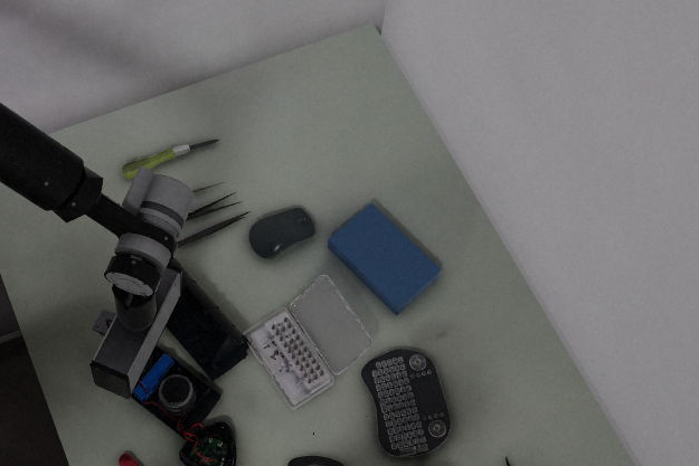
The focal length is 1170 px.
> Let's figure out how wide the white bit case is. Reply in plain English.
The physical width of the white bit case comes out to 14 cm.
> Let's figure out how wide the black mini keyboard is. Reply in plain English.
The physical width of the black mini keyboard comes out to 9 cm.
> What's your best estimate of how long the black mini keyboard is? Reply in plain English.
At full length, the black mini keyboard measures close to 14 cm.
